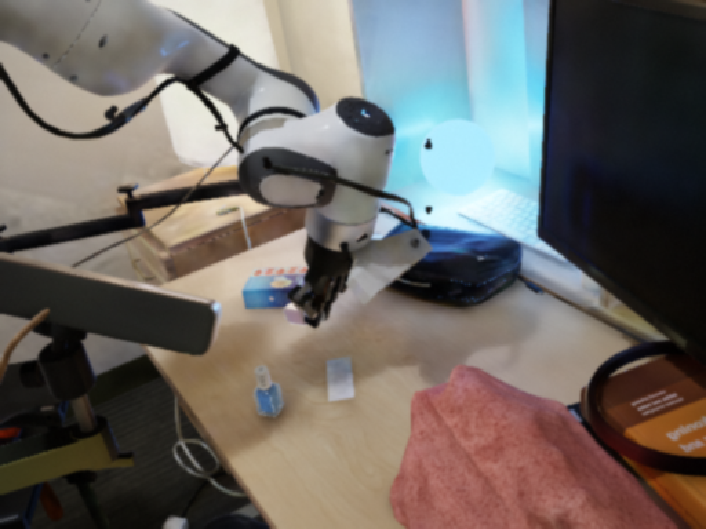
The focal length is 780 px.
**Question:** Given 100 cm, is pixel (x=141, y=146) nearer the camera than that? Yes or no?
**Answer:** No

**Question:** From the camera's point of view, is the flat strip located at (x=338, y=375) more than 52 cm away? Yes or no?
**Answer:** Yes

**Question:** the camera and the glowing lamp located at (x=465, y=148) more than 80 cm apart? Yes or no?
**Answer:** Yes

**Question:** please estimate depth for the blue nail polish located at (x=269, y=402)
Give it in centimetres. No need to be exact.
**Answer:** 102

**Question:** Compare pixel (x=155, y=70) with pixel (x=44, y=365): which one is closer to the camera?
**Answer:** pixel (x=44, y=365)

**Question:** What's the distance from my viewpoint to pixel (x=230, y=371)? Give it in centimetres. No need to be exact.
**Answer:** 115

